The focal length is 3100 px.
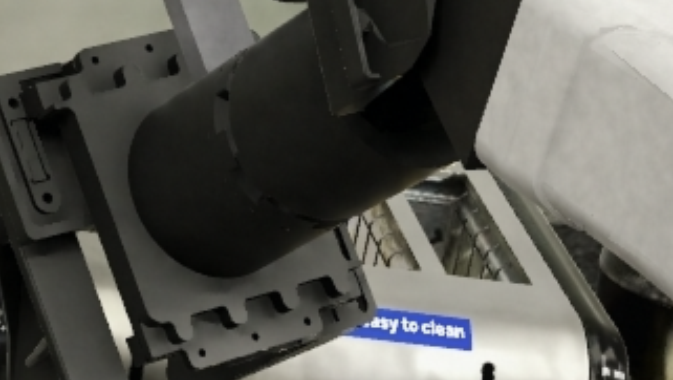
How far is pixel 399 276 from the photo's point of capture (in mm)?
1258

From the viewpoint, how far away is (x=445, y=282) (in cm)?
126.1

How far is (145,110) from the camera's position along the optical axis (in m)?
0.91

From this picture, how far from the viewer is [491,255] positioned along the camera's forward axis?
1348 millimetres

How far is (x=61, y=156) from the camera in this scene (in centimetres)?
91.4

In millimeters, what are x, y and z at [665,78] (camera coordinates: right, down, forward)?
(76, -26, 718)

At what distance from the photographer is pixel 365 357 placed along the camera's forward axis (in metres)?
1.21

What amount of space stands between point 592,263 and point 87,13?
0.34 meters

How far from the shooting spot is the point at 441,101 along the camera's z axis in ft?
2.53

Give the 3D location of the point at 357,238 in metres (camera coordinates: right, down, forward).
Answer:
(0.009, 0.022, 1.392)

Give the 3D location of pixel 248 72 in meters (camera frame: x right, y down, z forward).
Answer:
(-0.024, -0.032, 0.853)

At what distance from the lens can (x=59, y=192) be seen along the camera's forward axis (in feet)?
2.98

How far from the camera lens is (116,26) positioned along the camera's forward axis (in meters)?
1.46
